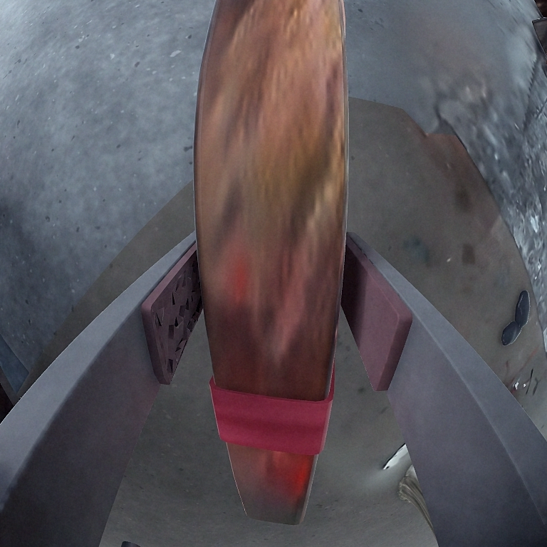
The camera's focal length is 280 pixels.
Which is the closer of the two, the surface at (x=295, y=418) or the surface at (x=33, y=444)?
the surface at (x=33, y=444)

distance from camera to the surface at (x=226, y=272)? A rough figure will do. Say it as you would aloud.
six centimetres

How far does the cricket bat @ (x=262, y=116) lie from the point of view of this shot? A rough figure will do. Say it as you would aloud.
six centimetres

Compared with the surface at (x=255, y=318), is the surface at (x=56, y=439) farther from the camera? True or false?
false

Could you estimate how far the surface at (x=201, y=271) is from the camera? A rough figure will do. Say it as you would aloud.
six centimetres

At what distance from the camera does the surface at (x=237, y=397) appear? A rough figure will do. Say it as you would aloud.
six centimetres

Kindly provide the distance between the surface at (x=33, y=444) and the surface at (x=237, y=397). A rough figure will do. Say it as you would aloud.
five centimetres

